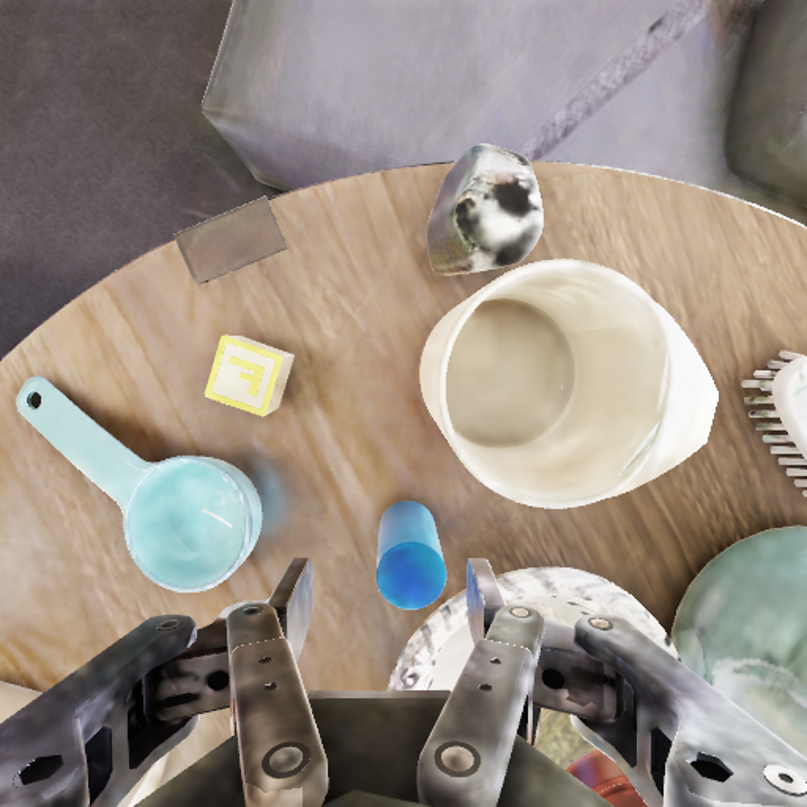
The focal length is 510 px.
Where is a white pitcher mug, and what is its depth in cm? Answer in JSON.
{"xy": [538, 344], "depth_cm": 25.3}
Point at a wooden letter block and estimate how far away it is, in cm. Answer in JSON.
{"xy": [254, 368], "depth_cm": 22.7}
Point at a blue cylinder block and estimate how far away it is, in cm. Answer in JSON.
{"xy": [416, 557], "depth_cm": 20.8}
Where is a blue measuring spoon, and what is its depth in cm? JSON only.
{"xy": [189, 546], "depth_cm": 25.7}
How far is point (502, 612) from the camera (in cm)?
12.9
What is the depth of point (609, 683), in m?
0.117
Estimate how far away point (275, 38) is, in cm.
86.3
